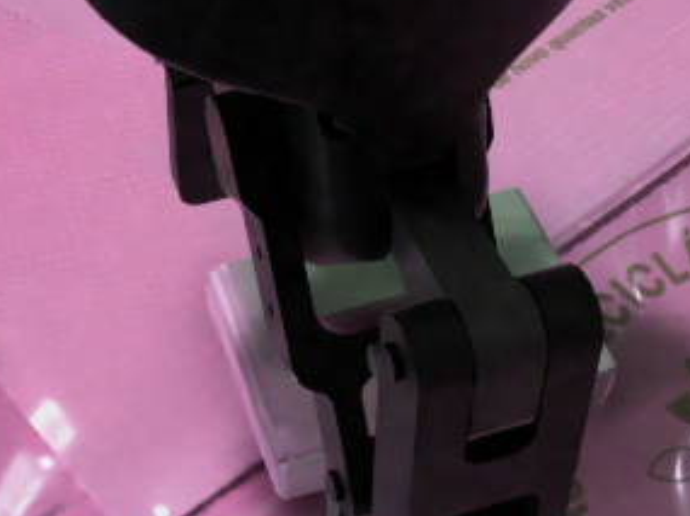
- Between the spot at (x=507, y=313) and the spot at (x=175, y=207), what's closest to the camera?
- The spot at (x=507, y=313) is nearer the lens.
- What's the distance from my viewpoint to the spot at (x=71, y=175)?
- Roughly 40.1 centimeters from the viewpoint.
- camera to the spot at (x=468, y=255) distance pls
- Its depth is about 19.1 centimeters.
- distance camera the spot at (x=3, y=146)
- 40.7 centimeters or so.
